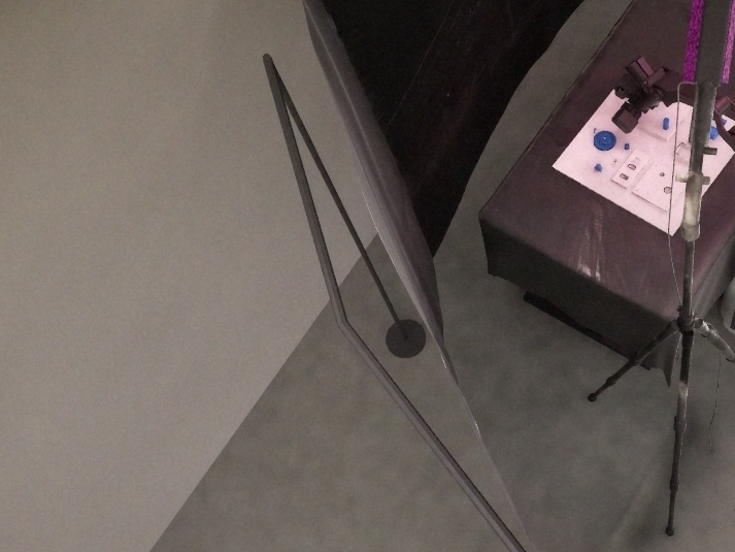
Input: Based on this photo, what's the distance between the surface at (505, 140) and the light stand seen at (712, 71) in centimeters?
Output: 167
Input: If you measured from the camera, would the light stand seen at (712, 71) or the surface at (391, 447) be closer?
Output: light stand seen at (712, 71)
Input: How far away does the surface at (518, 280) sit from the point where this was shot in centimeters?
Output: 309
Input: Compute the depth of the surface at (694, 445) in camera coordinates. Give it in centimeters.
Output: 328
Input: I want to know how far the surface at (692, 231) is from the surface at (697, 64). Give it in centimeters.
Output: 36
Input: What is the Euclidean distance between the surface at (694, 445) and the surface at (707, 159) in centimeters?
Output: 95
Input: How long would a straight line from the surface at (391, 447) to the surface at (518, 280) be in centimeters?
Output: 76
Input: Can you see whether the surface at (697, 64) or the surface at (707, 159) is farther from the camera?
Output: surface at (707, 159)
